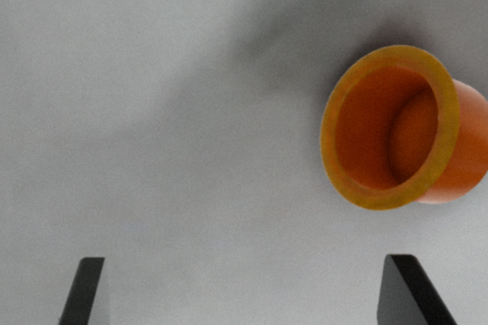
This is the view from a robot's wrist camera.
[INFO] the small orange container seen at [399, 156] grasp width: 5.3 cm
